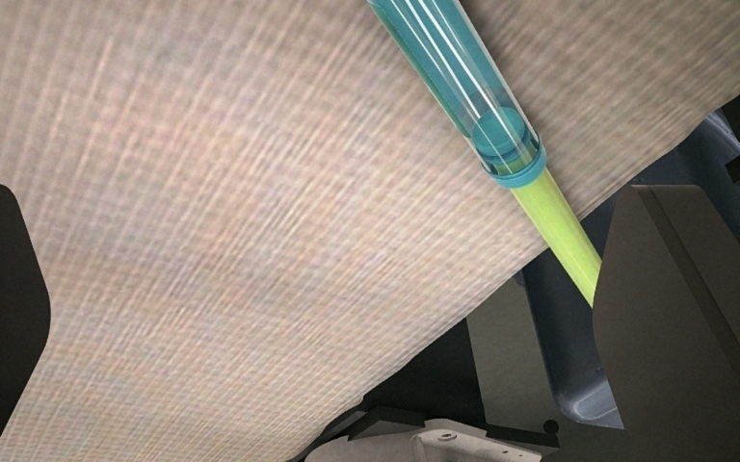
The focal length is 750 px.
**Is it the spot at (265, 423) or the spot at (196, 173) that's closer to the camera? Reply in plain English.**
Checking the spot at (265, 423) against the spot at (196, 173), the one with less depth is the spot at (196, 173).

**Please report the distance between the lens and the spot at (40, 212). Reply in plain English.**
Along the camera's viewing axis, the spot at (40, 212) is 0.369 m out.

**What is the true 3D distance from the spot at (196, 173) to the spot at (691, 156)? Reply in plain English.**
The straight-line distance between the spot at (196, 173) and the spot at (691, 156) is 0.368 m.

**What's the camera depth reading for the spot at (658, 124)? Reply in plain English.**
The spot at (658, 124) appears at a camera distance of 0.360 m.

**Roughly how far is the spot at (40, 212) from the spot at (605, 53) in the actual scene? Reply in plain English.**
Between the spot at (40, 212) and the spot at (605, 53), the distance is 0.274 m.

